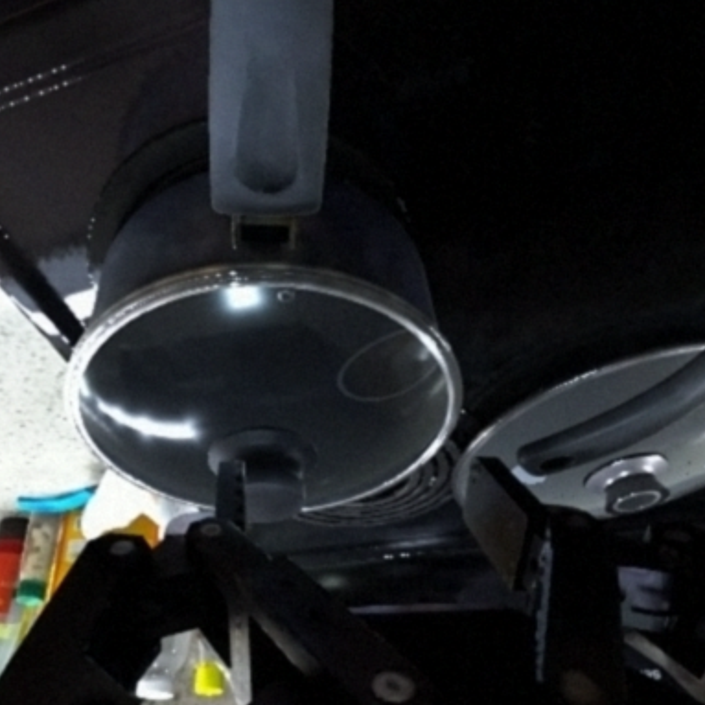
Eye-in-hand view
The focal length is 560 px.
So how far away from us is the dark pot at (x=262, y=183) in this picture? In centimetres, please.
about 20.7 cm
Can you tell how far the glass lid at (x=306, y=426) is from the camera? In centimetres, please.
about 25.7 cm
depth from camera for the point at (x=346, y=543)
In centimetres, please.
about 63.6 cm
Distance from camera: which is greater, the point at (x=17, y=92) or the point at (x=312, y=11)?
the point at (x=17, y=92)
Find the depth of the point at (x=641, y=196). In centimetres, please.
about 34.2 cm
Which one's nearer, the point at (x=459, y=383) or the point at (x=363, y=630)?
the point at (x=363, y=630)
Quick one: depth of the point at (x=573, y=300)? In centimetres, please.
about 39.0 cm
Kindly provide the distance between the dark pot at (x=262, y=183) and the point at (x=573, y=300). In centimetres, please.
about 24.7 cm
